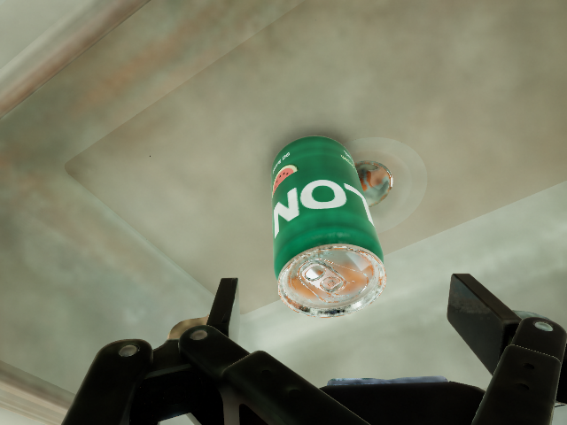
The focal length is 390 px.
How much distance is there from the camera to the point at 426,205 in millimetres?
301

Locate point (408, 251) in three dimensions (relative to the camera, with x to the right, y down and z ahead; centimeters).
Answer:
(10.6, 3.3, 33.0)

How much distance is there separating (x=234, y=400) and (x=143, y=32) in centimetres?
18.2

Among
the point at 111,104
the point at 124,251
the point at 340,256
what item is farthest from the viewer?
the point at 124,251

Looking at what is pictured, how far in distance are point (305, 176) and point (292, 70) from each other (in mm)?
65

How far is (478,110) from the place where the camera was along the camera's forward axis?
0.250 meters

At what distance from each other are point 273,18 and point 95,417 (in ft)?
0.648

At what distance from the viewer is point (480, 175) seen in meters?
0.284

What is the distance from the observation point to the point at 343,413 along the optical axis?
0.252ft

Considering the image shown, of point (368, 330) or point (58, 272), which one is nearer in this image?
point (58, 272)

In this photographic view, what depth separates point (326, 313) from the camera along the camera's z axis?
20.9 centimetres

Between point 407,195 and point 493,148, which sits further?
point 407,195

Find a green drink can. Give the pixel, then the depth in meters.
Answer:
(345, 255), 0.183 meters

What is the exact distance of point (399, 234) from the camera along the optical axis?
319mm

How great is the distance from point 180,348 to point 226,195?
0.606 ft

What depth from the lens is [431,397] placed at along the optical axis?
0.295 feet

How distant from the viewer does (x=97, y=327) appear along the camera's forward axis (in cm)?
28.7

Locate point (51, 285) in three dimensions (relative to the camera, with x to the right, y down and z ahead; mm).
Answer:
(-160, 50, 269)
